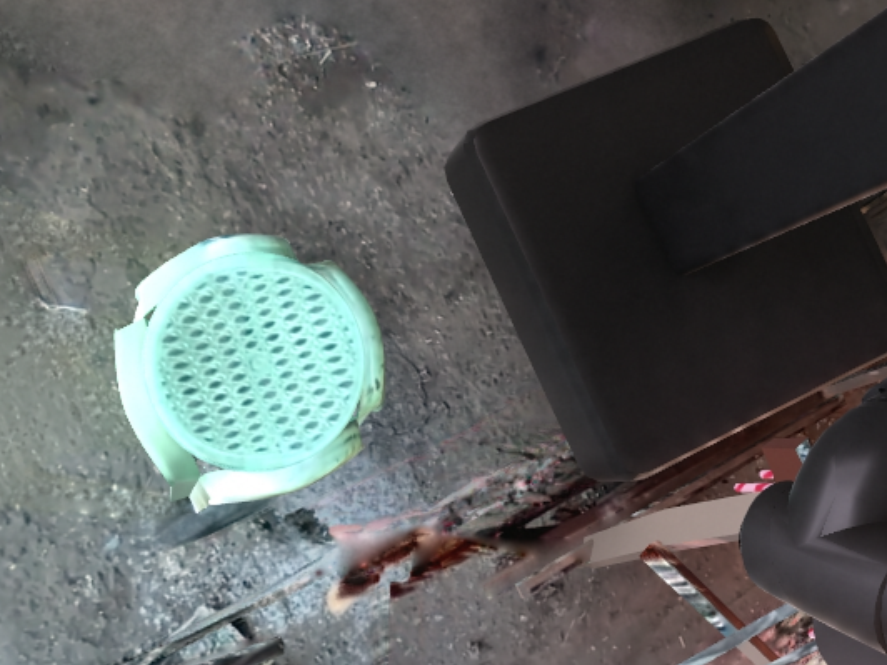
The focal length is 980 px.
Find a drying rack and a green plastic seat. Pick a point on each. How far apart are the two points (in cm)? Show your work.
Drying rack: pixel (661, 535), depth ≈ 132.8 cm
Green plastic seat: pixel (222, 370), depth ≈ 119.7 cm
Offset across the image ≈ 61.7 cm
Depth offset = 132.8 - 119.7 = 13.1 cm
Straight-line distance = √(offset across the image² + depth offset²) = √(61.7² + 13.1²) = 63.1 cm
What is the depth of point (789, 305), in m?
1.525
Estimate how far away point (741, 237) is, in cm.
131.1
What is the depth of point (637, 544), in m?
1.414
